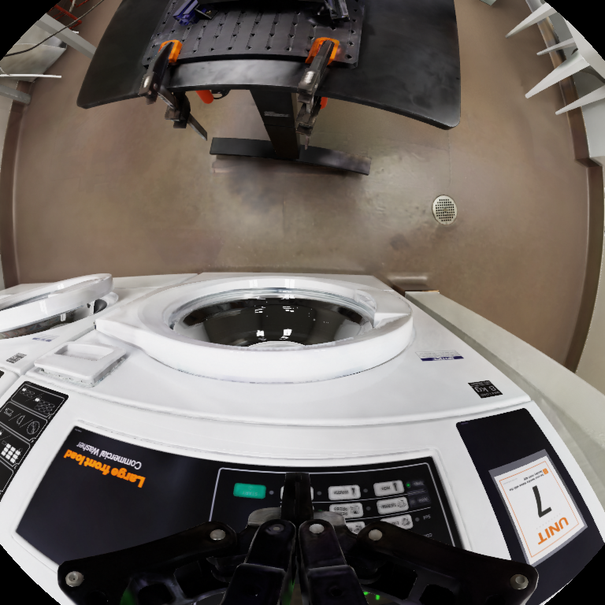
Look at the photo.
Which is closer: the warm button at (x=349, y=491), the detergent drawer at (x=90, y=366)? Tell me briefly. The warm button, by the look of it.
Which is closer: the normal button at (x=387, y=504), the point at (x=196, y=212)? Tell me briefly. The normal button at (x=387, y=504), by the look of it.
How far is the hot button at (x=392, y=487) from where the picture was taken? Answer in a sentence. The hot button at (x=392, y=487) sits about 15.9 cm away.
